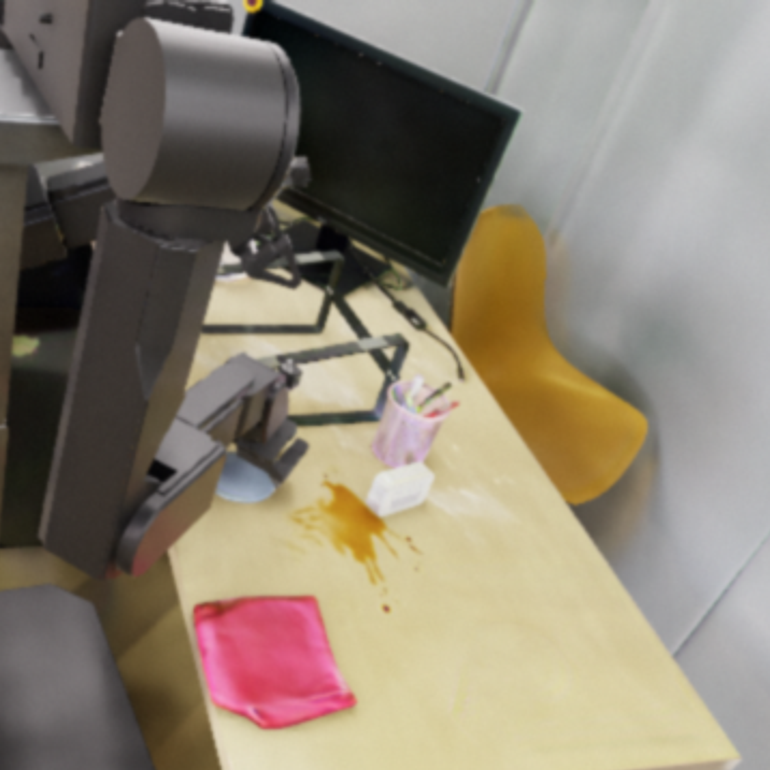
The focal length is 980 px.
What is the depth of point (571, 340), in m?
2.601
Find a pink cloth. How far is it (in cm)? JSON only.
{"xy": [282, 654], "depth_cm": 105.9}
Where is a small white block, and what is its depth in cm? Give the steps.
Position in the image: (416, 478)
Endpoints: (365, 500), (434, 477)
Apparent size = sqrt((434 - 365)**2 + (500 - 477)**2) = 73 px
Real size ~ 9.6 cm
Depth = focal length * real size / apparent size = 980 * 9.6 / 73 = 128.9 cm
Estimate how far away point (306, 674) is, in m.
1.047
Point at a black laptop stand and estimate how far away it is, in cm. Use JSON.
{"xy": [379, 345], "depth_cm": 135.7}
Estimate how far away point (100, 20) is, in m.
0.700
